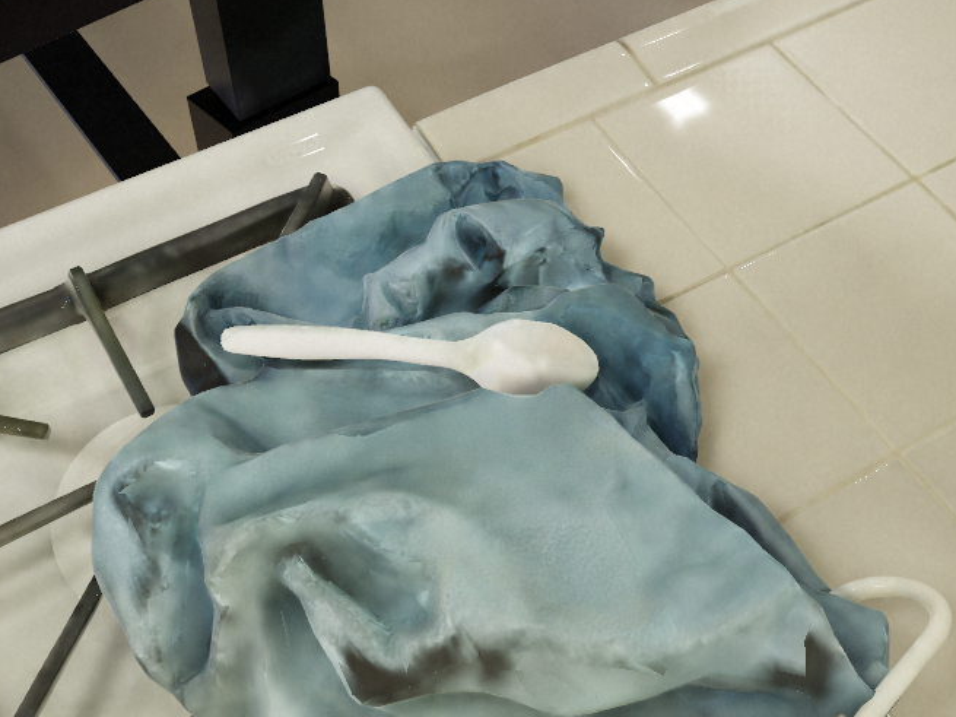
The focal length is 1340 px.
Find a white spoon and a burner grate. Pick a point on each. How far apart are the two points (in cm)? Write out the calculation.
White spoon: pixel (514, 355), depth ≈ 49.5 cm
Burner grate: pixel (136, 279), depth ≈ 60.0 cm
Gap across the image ≈ 16.7 cm
Depth gap = 60.0 - 49.5 = 10.5 cm
Straight-line distance = √(gap across the image² + depth gap²) = √(16.7² + 10.5²) = 19.7 cm
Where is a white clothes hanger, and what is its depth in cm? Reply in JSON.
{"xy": [930, 600], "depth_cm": 45.3}
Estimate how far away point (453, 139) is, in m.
0.65
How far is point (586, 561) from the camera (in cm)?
42.2
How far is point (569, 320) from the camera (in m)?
0.51
